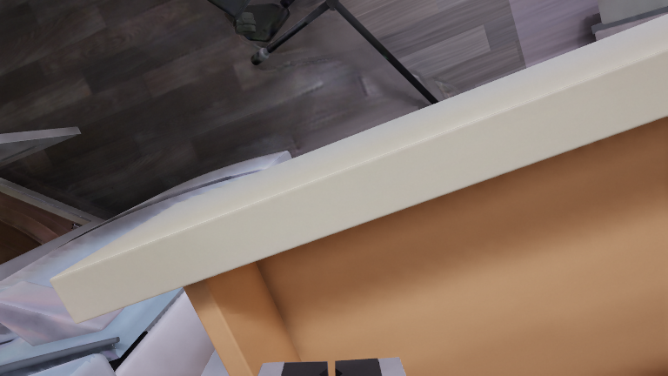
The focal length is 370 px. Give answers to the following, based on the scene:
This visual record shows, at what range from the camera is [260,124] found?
97.7cm

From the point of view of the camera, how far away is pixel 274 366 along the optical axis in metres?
0.079

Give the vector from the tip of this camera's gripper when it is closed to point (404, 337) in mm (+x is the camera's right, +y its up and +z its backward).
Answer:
(40, -38, -123)

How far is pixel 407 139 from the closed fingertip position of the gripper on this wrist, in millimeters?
75

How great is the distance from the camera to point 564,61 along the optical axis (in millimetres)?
160

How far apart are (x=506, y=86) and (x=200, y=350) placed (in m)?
0.308

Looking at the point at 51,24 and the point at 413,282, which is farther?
the point at 51,24

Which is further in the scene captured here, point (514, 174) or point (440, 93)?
point (440, 93)

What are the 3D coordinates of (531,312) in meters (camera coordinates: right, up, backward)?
(0.108, -0.069, -0.201)

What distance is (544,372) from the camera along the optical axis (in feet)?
0.689

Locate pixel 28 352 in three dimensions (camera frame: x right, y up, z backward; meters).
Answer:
(-0.206, -0.111, -0.247)

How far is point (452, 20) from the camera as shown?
89.7 centimetres

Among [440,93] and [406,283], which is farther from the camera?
[440,93]

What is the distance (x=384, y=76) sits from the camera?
3.066 ft

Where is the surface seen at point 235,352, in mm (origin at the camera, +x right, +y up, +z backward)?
(-42, -69, -154)

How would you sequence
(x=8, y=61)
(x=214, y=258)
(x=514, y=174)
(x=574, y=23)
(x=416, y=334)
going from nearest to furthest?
(x=214, y=258)
(x=514, y=174)
(x=416, y=334)
(x=574, y=23)
(x=8, y=61)

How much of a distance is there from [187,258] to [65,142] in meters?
1.138

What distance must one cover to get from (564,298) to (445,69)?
0.825m

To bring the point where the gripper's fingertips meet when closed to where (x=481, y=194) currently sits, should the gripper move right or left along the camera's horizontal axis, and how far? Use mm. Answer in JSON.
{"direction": "right", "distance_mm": 76}

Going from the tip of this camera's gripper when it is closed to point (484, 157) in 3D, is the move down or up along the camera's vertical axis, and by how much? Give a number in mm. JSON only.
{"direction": "up", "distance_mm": 56}

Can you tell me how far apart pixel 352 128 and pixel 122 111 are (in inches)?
24.47

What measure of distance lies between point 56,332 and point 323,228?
0.243 metres

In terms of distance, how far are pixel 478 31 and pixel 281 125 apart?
1.796ft

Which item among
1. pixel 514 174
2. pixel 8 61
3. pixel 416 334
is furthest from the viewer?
pixel 8 61

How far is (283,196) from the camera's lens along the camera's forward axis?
4.57 inches

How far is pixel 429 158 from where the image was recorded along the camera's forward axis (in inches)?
4.38

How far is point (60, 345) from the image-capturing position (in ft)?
0.803
